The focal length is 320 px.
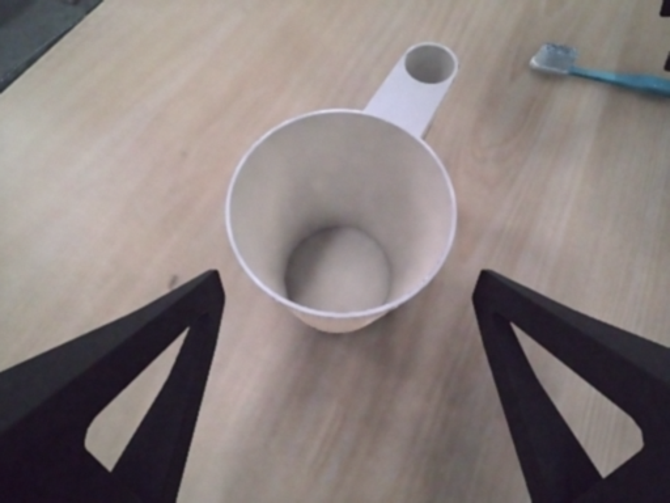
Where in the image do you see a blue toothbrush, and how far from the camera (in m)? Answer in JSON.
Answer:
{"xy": [563, 60], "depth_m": 0.236}

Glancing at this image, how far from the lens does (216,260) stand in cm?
19.7

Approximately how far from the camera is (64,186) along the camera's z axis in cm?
21.3

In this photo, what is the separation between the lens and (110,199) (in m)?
0.210

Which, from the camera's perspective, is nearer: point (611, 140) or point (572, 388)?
point (572, 388)

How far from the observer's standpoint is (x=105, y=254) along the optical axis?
19.7cm

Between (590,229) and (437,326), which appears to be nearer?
(437,326)

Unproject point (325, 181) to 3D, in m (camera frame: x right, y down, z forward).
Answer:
(-0.005, -0.034, 0.152)

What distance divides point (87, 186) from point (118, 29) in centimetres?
14.8

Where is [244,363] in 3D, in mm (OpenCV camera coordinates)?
(-51, 63, 177)

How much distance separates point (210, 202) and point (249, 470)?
157 mm

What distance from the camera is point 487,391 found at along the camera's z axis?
0.567ft

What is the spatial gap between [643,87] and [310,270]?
282 mm

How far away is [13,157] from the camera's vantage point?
220 millimetres

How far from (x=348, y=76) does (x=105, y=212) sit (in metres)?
0.199

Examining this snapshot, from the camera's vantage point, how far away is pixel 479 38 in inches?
10.19

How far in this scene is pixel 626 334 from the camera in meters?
0.064

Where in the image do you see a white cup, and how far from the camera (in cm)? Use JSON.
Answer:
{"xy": [348, 237], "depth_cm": 19.9}

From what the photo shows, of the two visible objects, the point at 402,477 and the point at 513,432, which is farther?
the point at 402,477
